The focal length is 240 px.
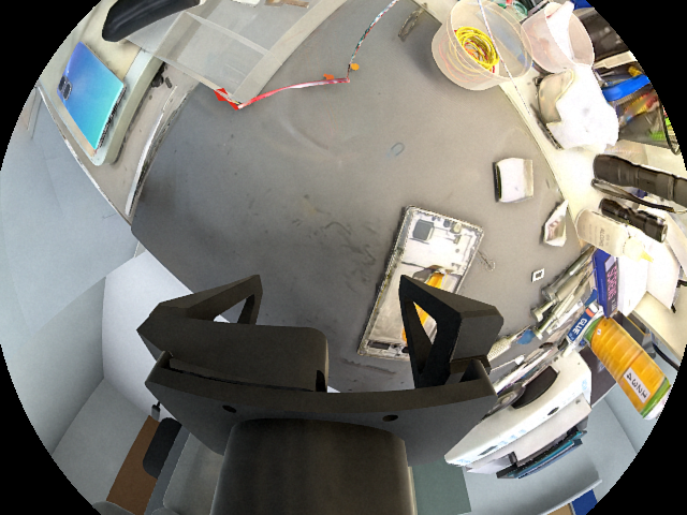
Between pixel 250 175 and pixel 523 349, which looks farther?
pixel 523 349

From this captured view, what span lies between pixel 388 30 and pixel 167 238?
0.907ft

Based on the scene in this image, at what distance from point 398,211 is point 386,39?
144 mm

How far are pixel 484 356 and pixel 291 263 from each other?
0.556ft

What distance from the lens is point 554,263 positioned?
0.203 meters

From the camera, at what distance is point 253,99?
0.493 ft

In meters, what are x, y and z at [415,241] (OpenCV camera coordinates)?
(0.059, -0.013, 0.194)

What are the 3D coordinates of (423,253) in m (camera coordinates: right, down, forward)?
(0.067, -0.003, 0.198)

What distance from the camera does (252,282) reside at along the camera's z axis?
13.6 centimetres

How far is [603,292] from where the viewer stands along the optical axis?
203 mm

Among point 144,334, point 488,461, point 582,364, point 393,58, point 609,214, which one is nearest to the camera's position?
point 144,334

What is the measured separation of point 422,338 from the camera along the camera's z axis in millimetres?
124

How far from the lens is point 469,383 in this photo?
0.051 m

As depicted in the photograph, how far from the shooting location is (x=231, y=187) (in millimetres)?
185

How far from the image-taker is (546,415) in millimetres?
239

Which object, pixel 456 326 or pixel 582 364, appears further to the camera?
pixel 582 364

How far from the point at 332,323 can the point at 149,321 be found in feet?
0.606
